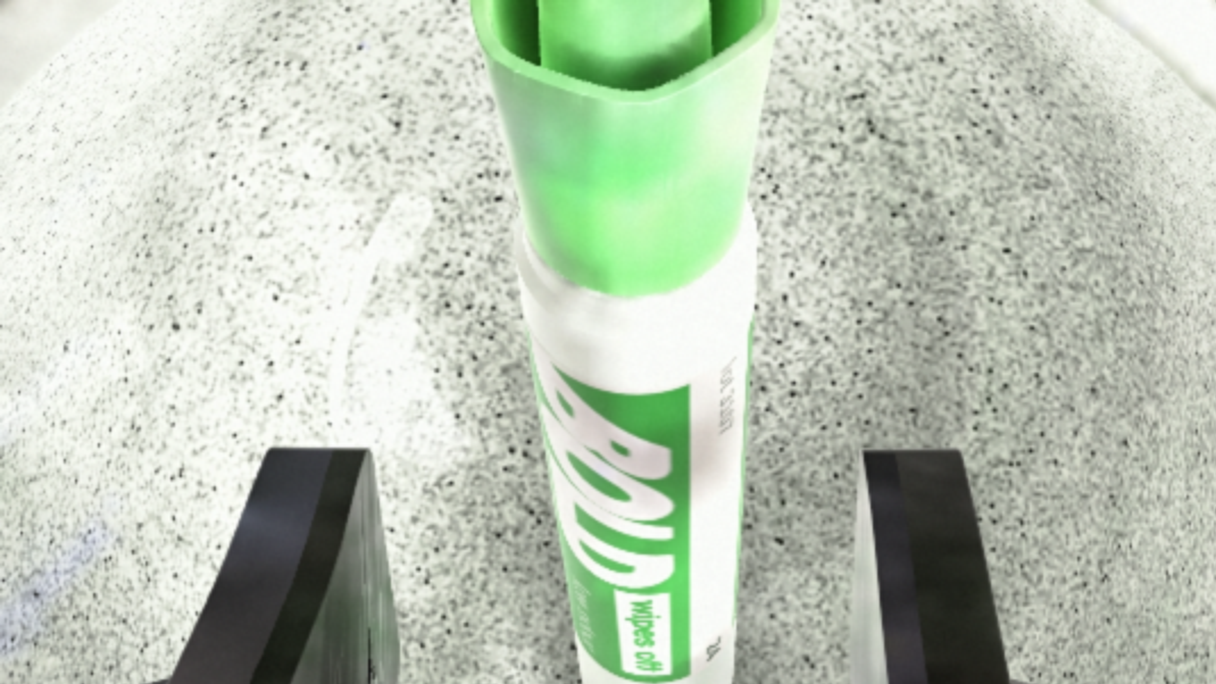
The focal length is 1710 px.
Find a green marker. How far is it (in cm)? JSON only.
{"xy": [621, 362], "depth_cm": 12.3}
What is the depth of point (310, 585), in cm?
11.1
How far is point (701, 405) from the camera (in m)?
0.13
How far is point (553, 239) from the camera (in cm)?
11.4
